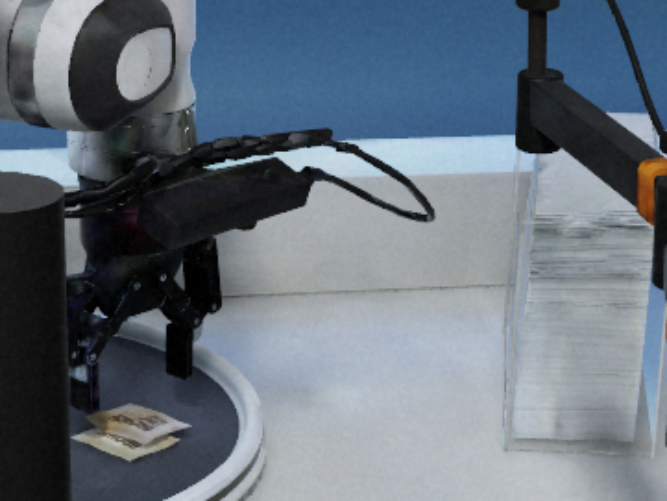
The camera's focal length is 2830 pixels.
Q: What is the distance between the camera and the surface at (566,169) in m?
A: about 2.10 m
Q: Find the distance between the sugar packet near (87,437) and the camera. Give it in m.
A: about 2.00 m
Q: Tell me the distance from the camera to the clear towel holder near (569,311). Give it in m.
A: about 2.01 m
